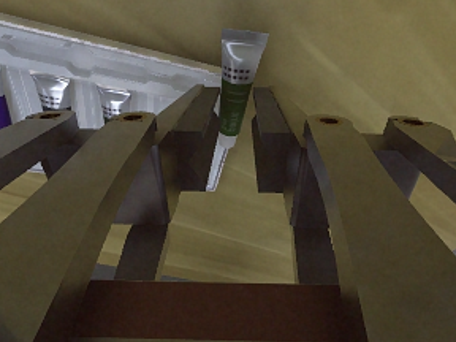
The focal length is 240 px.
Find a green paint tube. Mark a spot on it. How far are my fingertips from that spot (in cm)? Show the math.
Where the fingertips would meet: at (236, 106), depth ≈ 12.0 cm
Green paint tube: at (235, 78), depth ≈ 10.8 cm
Forward = object depth - fingertip depth = 10.8 - 12.0 = -1.2 cm
Right of the fingertips ≈ 0.0 cm
Down from the fingertips ≈ -1.0 cm
Straight-line distance = sqrt(forward^2 + right^2 + down^2) = sqrt((-1.2)^2 + 0.0^2 + (-1.0)^2) = 1.6 cm
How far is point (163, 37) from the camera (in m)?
0.136
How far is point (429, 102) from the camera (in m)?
0.186
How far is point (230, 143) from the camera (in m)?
0.140
